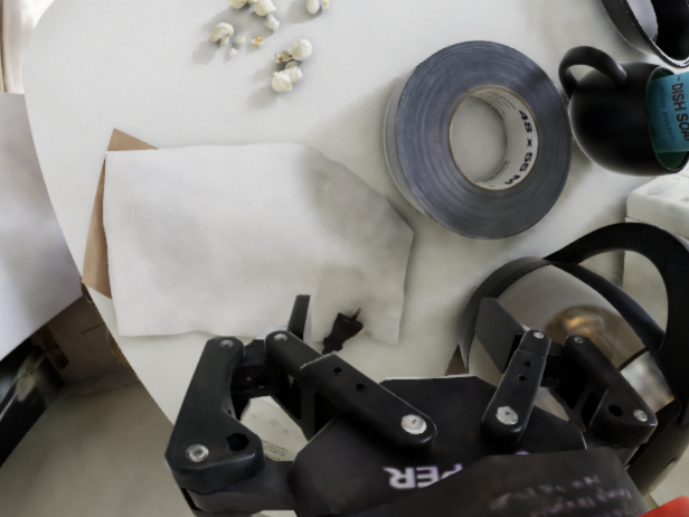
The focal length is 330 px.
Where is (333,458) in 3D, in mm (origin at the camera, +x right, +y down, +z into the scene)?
(-2, 46, 66)

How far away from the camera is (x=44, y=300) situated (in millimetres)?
654

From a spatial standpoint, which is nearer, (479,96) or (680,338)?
(680,338)

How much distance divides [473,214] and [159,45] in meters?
0.299

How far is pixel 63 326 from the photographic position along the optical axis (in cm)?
109.8

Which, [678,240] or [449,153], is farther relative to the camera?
[449,153]

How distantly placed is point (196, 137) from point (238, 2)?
119mm

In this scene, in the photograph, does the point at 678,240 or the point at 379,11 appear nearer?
the point at 678,240

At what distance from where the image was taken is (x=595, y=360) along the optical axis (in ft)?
0.308

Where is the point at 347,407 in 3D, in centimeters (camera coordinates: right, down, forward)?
(0.1, 3.8, 7.8)

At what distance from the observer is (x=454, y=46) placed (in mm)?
190

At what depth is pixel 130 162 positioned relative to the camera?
0.784 ft

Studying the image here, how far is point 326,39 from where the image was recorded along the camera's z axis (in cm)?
22.6

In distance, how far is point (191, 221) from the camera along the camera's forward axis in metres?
0.251

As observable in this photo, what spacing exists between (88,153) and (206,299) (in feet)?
0.611

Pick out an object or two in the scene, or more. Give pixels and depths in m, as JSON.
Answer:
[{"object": "white napkin", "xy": [166, 254], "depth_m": 0.264}, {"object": "gray tape", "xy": [534, 146], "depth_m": 0.219}, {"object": "black power cord", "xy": [336, 338], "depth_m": 0.290}]

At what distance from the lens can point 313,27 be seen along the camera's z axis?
22.2 centimetres

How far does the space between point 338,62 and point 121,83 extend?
197 mm
